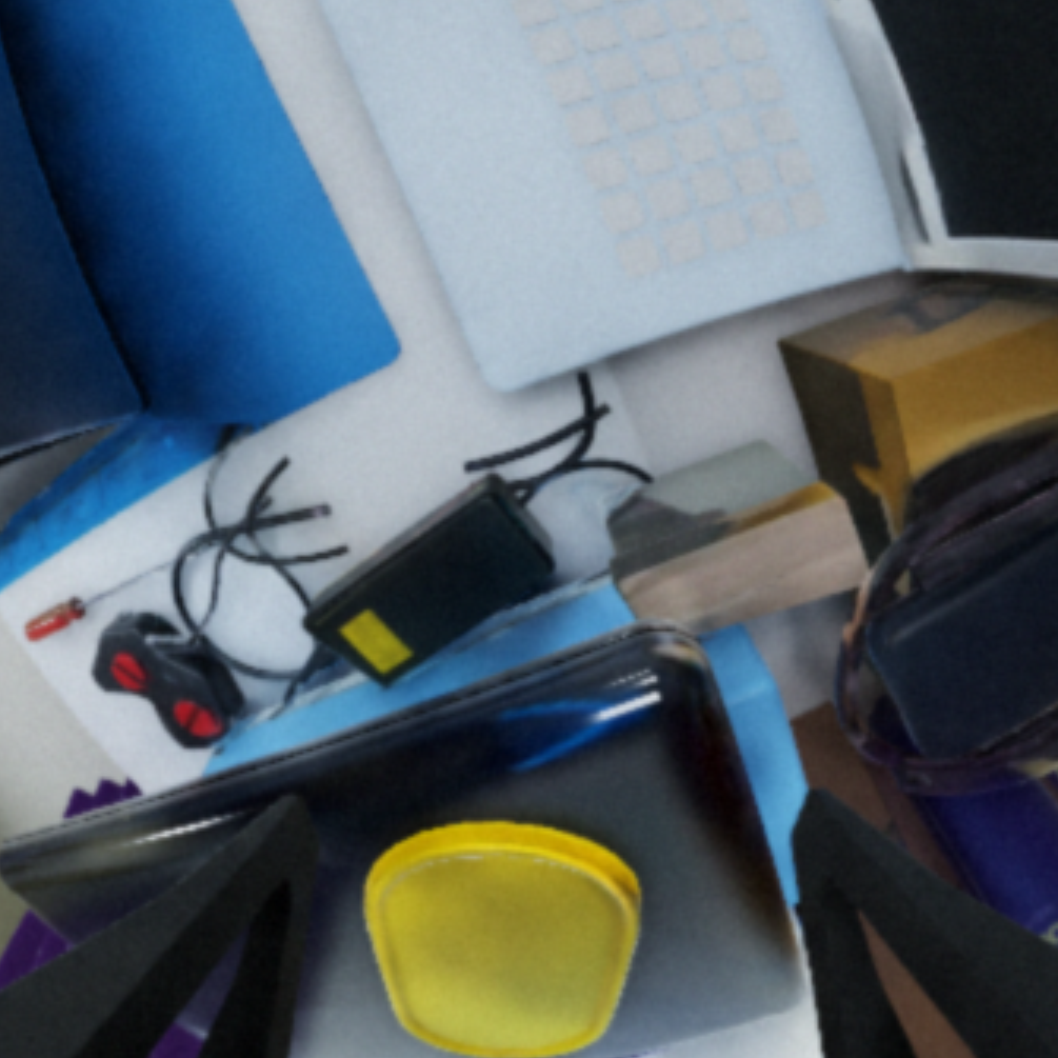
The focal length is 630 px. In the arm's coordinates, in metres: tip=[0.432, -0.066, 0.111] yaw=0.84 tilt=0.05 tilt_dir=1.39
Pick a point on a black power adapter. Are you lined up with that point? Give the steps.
Black power adapter: pixel (484, 570)
Spot straight below the gripper: (532, 468)
Gap right in the image ≈ -0.021 m
Gap up in the image ≈ -0.035 m
Image right, in the arm's axes = (cos(yaw), sin(yaw)) = (cos(0.84), sin(0.84)) = (0.667, 0.745)
Image up, in the arm's axes = (-sin(yaw), cos(yaw)) = (-0.745, 0.667)
Move = gap right × image right + gap up × image up = -0.021 × (0.667, 0.745) + (-0.035) × (-0.745, 0.667) = (0.012, -0.039) m
Goal = tip + move = (0.432, -0.066) + (0.012, -0.039) = (0.444, -0.105) m
Length of the move = √(0.012² + (-0.039)²) = 0.041 m
Lined up (within 0.02 m)? 0.041 ≥ 0.02, so no
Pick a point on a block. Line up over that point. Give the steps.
Block: pixel (765, 557)
Spot straight below the gripper: (532, 468)
Gap right in the image ≈ 0.076 m
Gap up in the image ≈ -0.003 m
Image right, in the arm's axes = (cos(yaw), sin(yaw)) = (cos(0.84), sin(0.84)) = (0.667, 0.745)
Image up, in the arm's axes = (-sin(yaw), cos(yaw)) = (-0.745, 0.667)
Move = gap right × image right + gap up × image up = 0.076 × (0.667, 0.745) + (-0.003) × (-0.745, 0.667) = (0.053, 0.055) m
Goal = tip + move = (0.432, -0.066) + (0.053, 0.055) = (0.485, -0.011) m
Length of the move = √(0.053² + 0.055²) = 0.076 m
Lined up to begin with (within 0.02 m)? 0.076 ≥ 0.02, so no
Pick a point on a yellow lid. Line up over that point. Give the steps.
Yellow lid: pixel (500, 974)
Spot straight below the gripper: (532, 468)
Gap right in the image ≈ -0.016 m
Gap up in the image ≈ -0.127 m
Image right, in the arm's axes = (cos(yaw), sin(yaw)) = (cos(0.84), sin(0.84)) = (0.667, 0.745)
Image up, in the arm's axes = (-sin(yaw), cos(yaw)) = (-0.745, 0.667)
Move = gap right × image right + gap up × image up = -0.016 × (0.667, 0.745) + (-0.127) × (-0.745, 0.667) = (0.084, -0.097) m
Goal = tip + move = (0.432, -0.066) + (0.084, -0.097) = (0.516, -0.163) m
Length of the move = √(0.084² + (-0.097)²) = 0.128 m
Lined up to begin with (within 0.02 m)? 0.128 ≥ 0.02, so no
